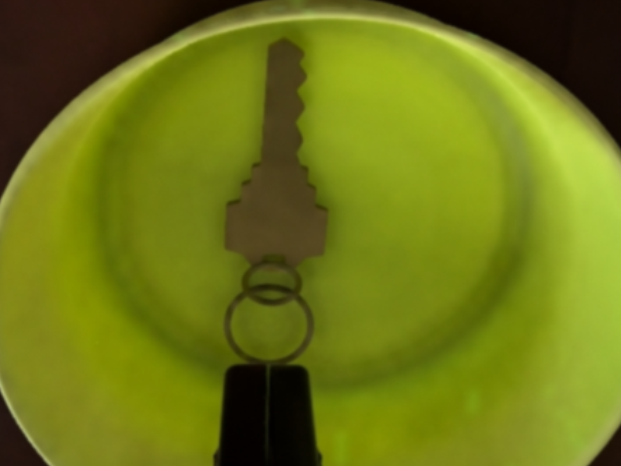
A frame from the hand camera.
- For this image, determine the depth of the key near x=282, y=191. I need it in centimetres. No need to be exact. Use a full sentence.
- The key near x=282, y=191 is at a depth of 22 centimeters.
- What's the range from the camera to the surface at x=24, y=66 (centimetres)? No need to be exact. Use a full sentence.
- In camera coordinates, the surface at x=24, y=66 has a depth of 21 centimeters.
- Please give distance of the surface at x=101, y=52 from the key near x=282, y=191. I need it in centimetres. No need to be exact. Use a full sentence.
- The estimated distance from the key near x=282, y=191 to the surface at x=101, y=52 is 5 centimeters.
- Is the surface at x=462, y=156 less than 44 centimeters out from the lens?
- Yes.
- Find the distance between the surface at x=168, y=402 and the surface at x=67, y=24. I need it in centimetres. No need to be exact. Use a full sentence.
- The distance separating the surface at x=168, y=402 and the surface at x=67, y=24 is roughly 9 centimeters.
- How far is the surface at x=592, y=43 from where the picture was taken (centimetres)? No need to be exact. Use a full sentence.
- In camera coordinates, the surface at x=592, y=43 has a depth of 21 centimeters.
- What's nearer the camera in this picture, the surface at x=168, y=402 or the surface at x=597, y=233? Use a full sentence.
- Checking the surface at x=168, y=402 against the surface at x=597, y=233, the one with less depth is the surface at x=597, y=233.
